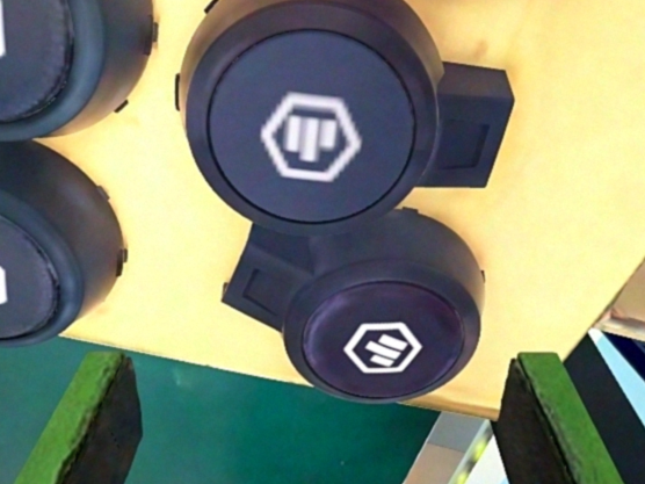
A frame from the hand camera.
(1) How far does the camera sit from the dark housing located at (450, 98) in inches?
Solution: 6.5in
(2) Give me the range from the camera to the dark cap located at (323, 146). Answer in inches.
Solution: 6.5in
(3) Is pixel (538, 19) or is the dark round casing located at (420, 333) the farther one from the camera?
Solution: The dark round casing located at (420, 333)
